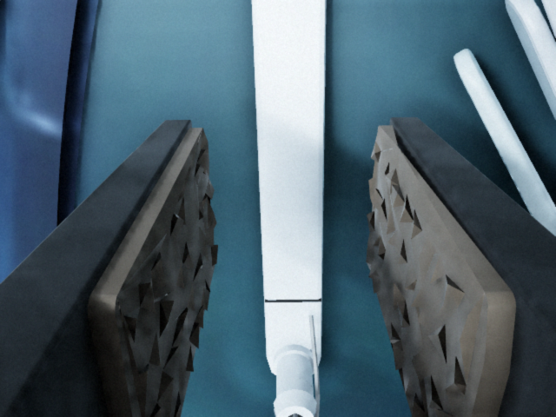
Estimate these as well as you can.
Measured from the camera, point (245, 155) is 0.107 meters away.
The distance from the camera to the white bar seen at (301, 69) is 0.095 meters.
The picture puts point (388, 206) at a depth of 0.067 meters.
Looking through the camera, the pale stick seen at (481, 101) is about 0.088 meters away.
